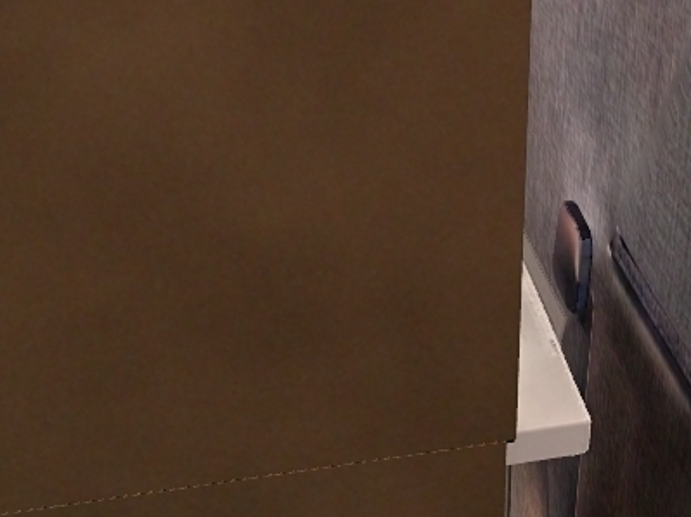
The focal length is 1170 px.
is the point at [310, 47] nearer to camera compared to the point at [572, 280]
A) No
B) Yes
B
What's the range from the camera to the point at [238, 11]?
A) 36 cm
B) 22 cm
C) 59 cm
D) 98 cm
A
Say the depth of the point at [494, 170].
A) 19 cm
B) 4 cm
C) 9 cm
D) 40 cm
D
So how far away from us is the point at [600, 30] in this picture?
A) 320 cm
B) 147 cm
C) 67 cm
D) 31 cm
C
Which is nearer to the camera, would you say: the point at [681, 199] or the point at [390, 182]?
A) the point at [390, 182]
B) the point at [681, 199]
A
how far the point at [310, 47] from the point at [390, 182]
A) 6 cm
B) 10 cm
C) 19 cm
A
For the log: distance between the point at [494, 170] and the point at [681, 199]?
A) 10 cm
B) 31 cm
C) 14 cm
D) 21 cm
D
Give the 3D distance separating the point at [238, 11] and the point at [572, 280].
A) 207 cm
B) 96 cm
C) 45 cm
C
